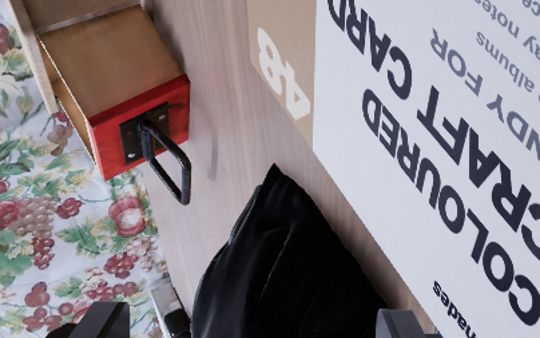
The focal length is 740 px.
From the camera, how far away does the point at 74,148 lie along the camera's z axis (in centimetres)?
111.5

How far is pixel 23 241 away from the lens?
3.964 feet

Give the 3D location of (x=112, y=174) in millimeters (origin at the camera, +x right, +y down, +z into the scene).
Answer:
(-145, 5, 685)

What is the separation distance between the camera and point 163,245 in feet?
4.325

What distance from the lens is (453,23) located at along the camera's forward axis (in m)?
0.199

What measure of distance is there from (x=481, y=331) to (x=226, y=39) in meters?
0.271

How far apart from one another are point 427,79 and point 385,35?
24 mm

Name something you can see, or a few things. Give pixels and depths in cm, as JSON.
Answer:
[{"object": "red fronted wooden drawer", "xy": [104, 55], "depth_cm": 61.3}]

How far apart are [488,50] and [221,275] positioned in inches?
10.69

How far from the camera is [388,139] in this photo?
0.872 ft

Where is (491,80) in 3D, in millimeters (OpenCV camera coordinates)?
(59, -23, 193)

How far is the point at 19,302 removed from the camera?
1.291 metres

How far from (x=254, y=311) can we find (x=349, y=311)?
49mm

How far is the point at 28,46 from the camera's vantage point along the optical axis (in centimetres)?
60.5

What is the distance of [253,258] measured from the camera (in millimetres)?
413
